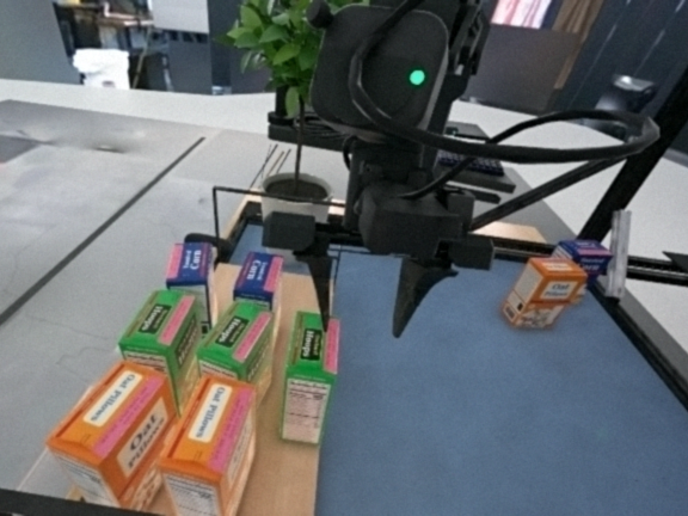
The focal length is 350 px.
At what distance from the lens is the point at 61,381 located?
1153mm

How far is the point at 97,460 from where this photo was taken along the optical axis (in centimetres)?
21.5

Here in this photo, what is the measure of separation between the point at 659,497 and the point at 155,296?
60.6cm

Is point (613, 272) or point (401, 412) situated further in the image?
point (613, 272)

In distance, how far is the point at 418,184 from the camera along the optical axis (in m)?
0.27

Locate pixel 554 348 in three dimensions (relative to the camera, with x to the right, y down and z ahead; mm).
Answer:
(341, 148, 611)

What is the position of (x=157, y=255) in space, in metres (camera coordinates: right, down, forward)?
(-1.006, -0.017, 1.787)

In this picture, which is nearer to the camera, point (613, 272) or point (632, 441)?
point (632, 441)

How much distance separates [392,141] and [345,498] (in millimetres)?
362

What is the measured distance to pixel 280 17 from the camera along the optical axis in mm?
444

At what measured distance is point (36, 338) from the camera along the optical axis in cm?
126.8

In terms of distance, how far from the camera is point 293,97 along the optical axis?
539mm

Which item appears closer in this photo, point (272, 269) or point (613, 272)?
point (272, 269)

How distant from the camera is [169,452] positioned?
22.6cm

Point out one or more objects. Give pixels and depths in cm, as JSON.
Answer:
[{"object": "orange cereal box", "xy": [214, 479], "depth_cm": 22.1}, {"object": "green cereal box", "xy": [307, 367], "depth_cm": 30.3}]

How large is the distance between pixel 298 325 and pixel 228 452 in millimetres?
128

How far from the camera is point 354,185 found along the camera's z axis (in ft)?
0.92

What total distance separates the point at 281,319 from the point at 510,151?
41.7 centimetres
